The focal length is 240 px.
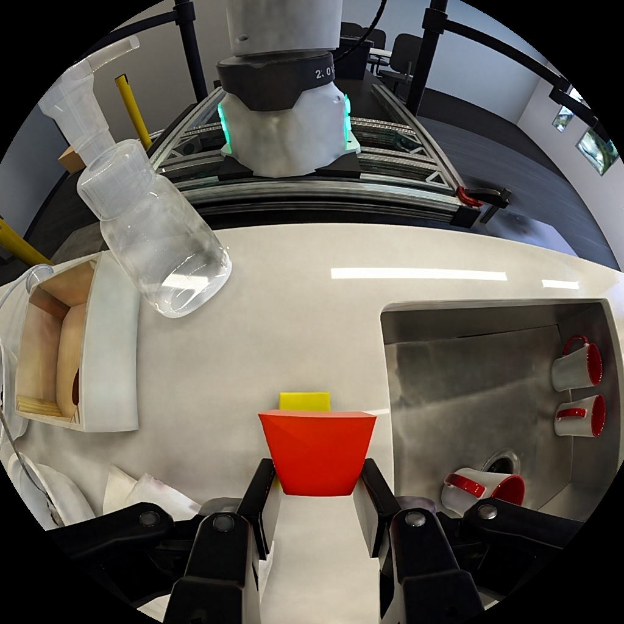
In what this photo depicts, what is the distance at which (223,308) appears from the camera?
18.2cm

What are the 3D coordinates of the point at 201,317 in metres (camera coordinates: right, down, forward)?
(-0.089, 0.004, 0.178)

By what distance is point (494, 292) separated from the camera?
0.637ft

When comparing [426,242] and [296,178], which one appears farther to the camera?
[296,178]

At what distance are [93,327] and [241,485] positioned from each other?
15.2 cm

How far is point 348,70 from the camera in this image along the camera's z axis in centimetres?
51.9

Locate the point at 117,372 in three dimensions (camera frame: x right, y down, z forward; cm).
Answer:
(-14.6, 4.5, 13.4)

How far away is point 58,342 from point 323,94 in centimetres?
38.9

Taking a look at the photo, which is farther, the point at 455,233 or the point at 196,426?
the point at 455,233

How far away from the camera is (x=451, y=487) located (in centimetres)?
24.5

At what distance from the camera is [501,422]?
303 mm

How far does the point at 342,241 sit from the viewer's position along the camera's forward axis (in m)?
0.208

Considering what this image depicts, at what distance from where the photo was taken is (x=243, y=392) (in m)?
0.158

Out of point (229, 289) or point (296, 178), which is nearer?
point (229, 289)

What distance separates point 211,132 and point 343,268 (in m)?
0.369

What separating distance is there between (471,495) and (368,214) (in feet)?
1.314

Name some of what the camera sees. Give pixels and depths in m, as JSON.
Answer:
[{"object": "wooden crate", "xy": [78, 312], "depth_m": 0.170}, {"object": "red block", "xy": [294, 438], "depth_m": 0.074}, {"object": "clear bottle", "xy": [198, 263], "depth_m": 0.141}]

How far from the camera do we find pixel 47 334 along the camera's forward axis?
0.453 feet
